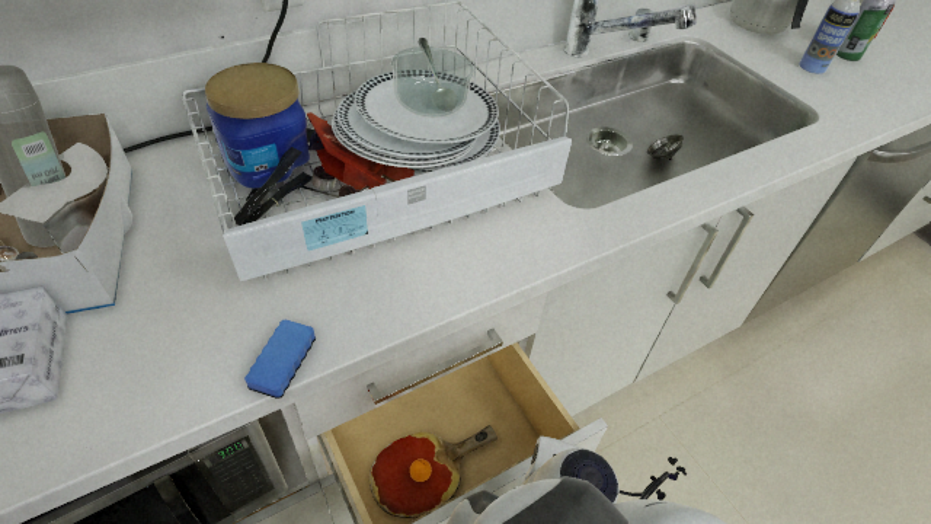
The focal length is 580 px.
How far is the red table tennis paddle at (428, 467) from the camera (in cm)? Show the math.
Physical size ≈ 25.6 cm
Edges: (372, 495), (495, 434)
Apparent size = √((495 - 372)² + (495 - 434)²) = 137 px
Distance = focal length · physical size / apparent size = 580 · 25.6 / 137 = 108.4 cm
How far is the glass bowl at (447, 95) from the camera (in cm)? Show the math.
Physical size ≈ 13.8 cm
Edges: (392, 82), (470, 82)
Apparent size = 470 - 392 = 78 px
Distance = focal length · physical size / apparent size = 580 · 13.8 / 78 = 102.6 cm
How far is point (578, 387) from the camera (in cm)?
147.3
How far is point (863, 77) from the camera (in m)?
1.427
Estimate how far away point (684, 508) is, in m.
0.379
